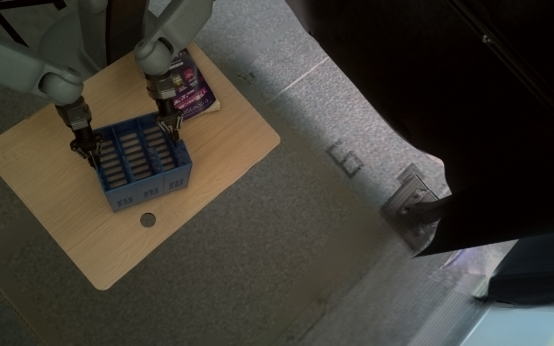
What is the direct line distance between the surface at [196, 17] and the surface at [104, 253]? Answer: They're about 0.77 m apart.
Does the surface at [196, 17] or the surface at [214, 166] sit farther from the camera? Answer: the surface at [214, 166]
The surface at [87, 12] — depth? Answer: Roughly 1.50 m.
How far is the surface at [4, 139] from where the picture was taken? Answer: I'd estimate 1.48 m.
